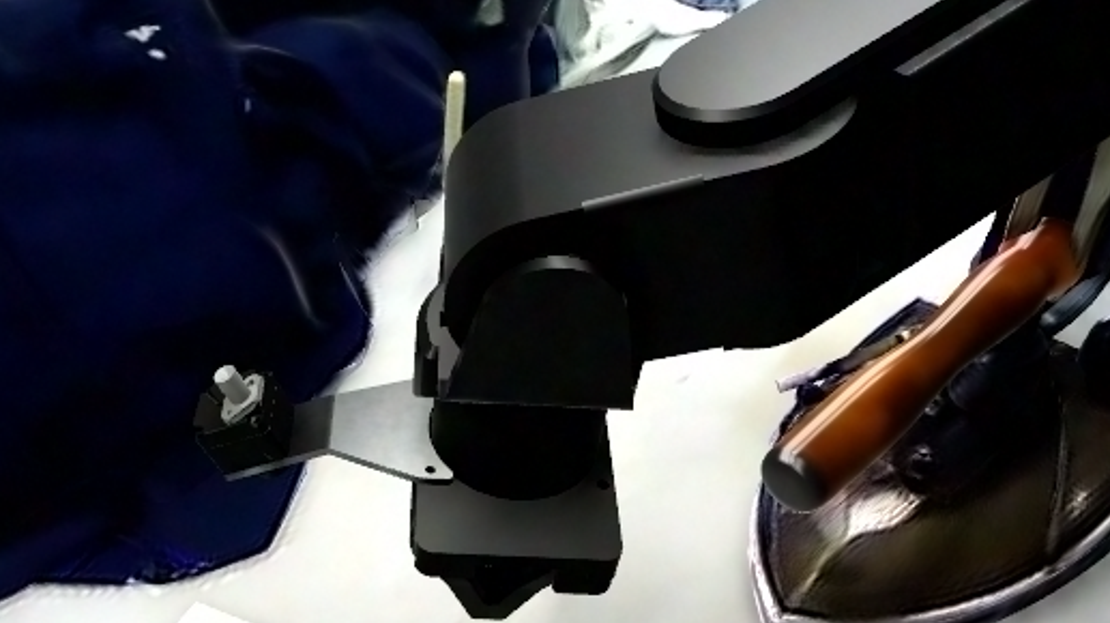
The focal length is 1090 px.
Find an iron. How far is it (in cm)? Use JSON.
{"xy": [928, 503], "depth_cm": 48.5}
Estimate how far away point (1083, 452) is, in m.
0.487
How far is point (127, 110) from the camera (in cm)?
58.5
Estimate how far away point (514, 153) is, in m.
0.291
